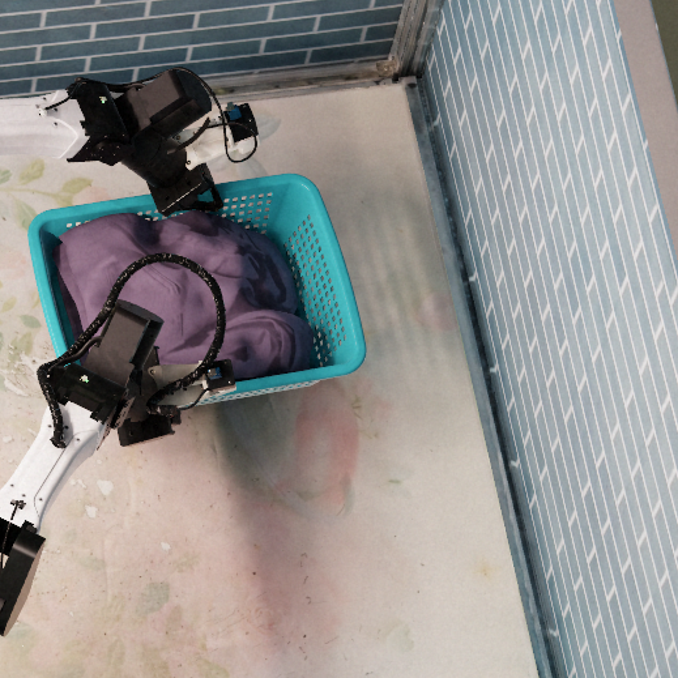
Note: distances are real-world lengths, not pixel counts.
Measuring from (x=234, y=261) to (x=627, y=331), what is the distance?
2.011 ft

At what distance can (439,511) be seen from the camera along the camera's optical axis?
177.44 inches

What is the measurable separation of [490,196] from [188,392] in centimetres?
48.3

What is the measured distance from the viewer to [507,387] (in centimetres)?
455.8

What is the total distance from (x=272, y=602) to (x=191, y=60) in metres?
0.71

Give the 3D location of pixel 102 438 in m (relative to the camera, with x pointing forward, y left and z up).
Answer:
(4.129, 0.251, -0.105)

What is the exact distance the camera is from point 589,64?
402.0 cm

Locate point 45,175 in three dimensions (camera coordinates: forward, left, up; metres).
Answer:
(4.632, 0.349, 0.194)

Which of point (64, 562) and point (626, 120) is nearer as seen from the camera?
point (626, 120)

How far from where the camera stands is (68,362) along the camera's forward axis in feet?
13.68

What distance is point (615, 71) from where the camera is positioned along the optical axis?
3.92 m

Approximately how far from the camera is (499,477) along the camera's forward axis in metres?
4.55

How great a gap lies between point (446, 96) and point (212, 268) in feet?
1.41

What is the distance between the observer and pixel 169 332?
4.39m

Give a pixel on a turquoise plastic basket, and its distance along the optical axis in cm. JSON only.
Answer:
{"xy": [286, 216], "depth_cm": 454.6}

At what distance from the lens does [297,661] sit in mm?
4403

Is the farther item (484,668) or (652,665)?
(484,668)
